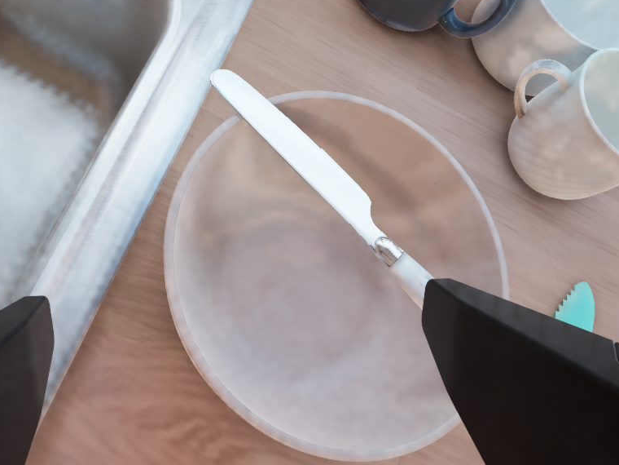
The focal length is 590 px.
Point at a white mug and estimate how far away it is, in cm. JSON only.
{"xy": [595, 135], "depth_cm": 38.6}
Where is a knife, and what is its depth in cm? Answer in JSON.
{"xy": [264, 115], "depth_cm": 31.4}
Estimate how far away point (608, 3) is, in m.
0.48
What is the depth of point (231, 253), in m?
0.37
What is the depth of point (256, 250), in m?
0.38
